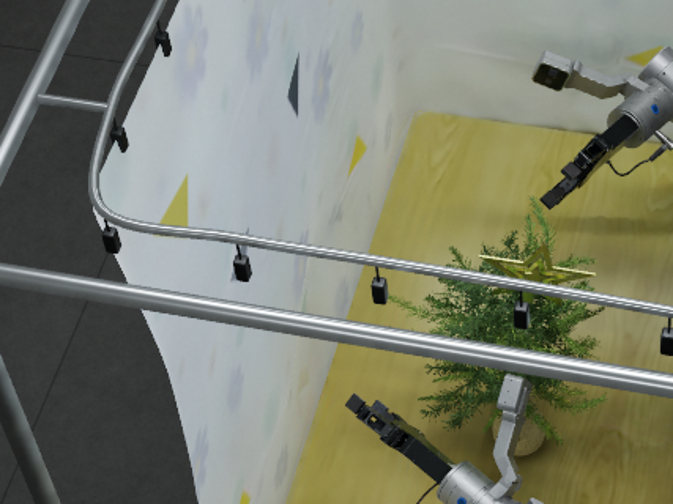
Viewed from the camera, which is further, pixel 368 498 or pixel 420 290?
pixel 420 290

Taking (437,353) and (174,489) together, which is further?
(174,489)

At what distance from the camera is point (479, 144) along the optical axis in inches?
116.96

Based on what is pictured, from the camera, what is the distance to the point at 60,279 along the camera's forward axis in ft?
5.412

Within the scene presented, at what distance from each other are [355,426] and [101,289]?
108.4 centimetres

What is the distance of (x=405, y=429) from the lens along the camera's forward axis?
2.321 metres

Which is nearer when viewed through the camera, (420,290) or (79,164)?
(420,290)

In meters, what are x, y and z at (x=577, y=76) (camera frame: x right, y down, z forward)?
(0.307, -0.223, 2.488)

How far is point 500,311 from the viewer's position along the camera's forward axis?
2.384 meters

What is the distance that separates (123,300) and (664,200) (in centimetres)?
140.3

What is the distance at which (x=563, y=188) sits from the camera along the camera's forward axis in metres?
2.448

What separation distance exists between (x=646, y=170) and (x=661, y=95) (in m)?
0.432

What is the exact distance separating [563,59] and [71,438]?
148.5 cm

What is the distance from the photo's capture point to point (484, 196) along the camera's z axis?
2.907 meters

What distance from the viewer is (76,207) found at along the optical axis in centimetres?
394.9

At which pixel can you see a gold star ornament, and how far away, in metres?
(522,268), 2.328 metres

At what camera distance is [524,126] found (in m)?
2.984

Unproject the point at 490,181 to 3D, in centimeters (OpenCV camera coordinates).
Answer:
(23.1, -10.5, 292.3)
